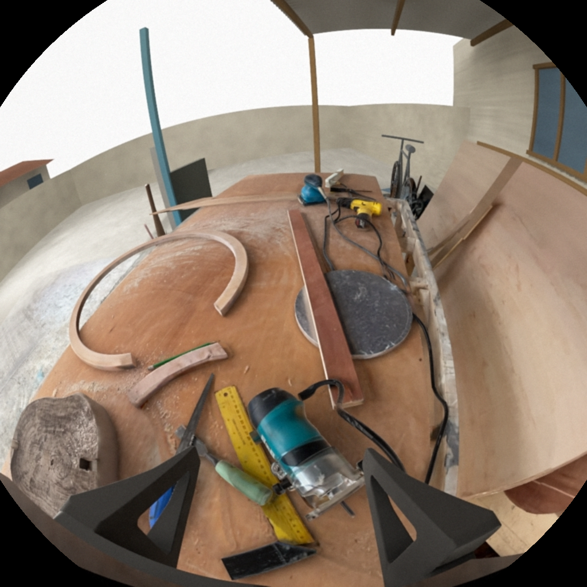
(1) The teal trim router near <329, 477>: more than 0.1 m from the lens or not? Yes or no?
Solution: yes
(2) Point <558, 274>: more than 0.2 m from the lens or not? Yes or no?
Solution: yes
(3) The long wooden strip near <200, 201>: more than 2.3 m from the lens or not? Yes or no?
Solution: no
(4) The black power cord near <389, 450>: more than 0.25 m from the lens or not? Yes or no?
Solution: no
(5) The reddish-brown wood strip near <326, 326>: more than 0.2 m from the lens or not? Yes or no?
Solution: yes
(6) The green handled chisel near <252, 490>: more than 0.1 m from the lens or not? Yes or no?
Solution: yes
(7) please estimate depth for point <541, 288>
(Unit: m)
Solution: 0.574 m
(8) depth of the curved light wood segment near <188, 364>
(Unit: m)
Solution: 0.401 m
